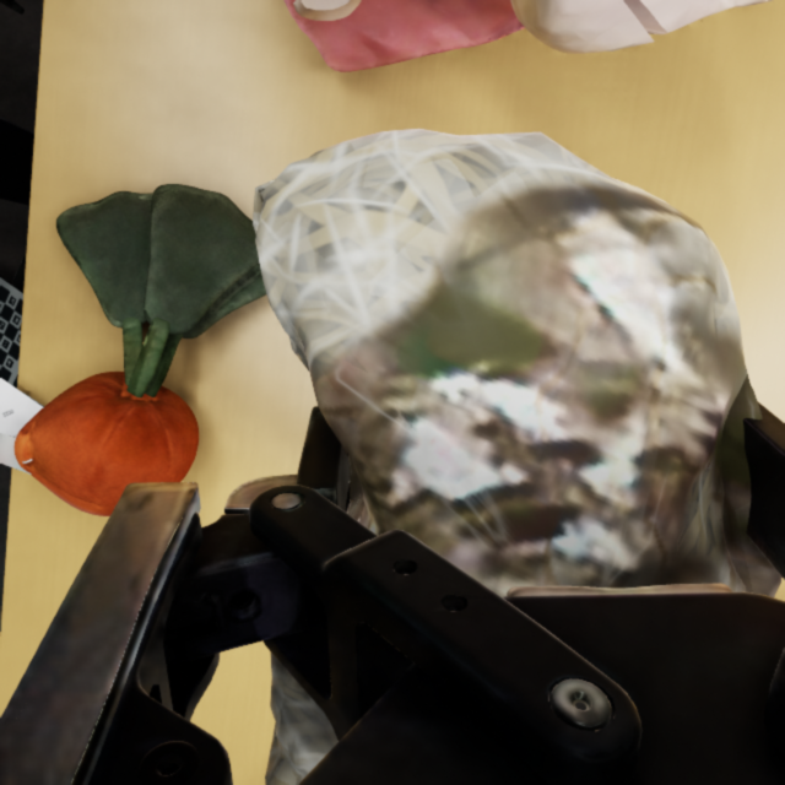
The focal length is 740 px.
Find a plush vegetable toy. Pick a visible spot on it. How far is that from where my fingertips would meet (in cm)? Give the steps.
Where the fingertips would meet: pixel (522, 422), depth ≈ 17.3 cm
Plush vegetable toy: pixel (157, 236), depth ≈ 40.2 cm
Ahead = object depth - fingertip depth = 40.2 - 17.3 = 22.9 cm
Right of the fingertips ≈ -15.7 cm
Down from the fingertips ≈ -9.2 cm
Straight-line distance = sqrt(ahead^2 + right^2 + down^2) = sqrt(22.9^2 + (-15.7)^2 + (-9.2)^2) = 29.2 cm
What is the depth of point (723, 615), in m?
0.094
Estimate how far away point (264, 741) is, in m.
0.472
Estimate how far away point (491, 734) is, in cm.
7.7
